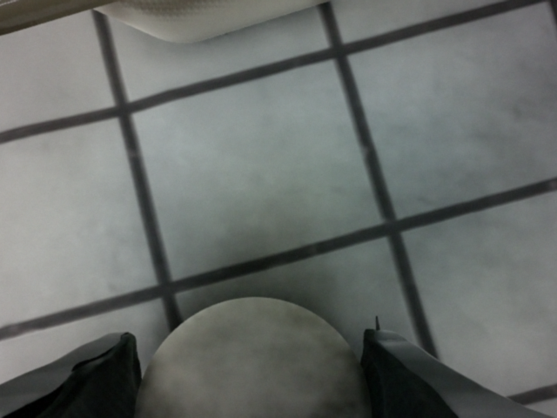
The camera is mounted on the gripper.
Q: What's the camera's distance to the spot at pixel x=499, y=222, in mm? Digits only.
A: 134
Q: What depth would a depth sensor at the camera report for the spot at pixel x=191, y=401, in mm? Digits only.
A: 95
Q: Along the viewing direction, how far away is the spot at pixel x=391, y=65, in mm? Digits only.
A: 139
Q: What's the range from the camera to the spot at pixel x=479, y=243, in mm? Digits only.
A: 134
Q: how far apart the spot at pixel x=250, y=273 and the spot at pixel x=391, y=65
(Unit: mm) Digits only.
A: 53
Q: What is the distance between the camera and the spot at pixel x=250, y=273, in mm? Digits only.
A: 134
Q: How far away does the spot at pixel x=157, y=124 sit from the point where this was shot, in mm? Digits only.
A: 139
